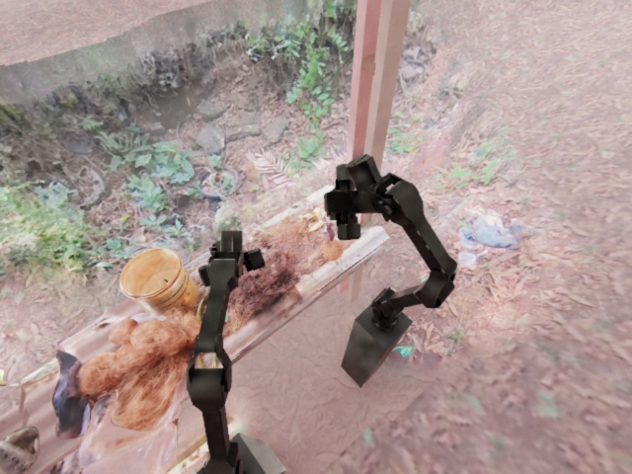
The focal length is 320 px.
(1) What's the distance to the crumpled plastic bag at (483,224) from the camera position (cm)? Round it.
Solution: 205
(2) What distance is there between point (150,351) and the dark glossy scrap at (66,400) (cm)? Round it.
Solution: 21
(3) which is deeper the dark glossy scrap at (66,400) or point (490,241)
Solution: point (490,241)
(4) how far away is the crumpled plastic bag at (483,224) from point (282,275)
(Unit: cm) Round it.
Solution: 152
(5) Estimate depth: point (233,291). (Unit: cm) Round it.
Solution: 110
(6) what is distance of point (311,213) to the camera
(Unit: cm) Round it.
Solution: 132
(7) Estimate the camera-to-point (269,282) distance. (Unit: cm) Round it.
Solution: 110
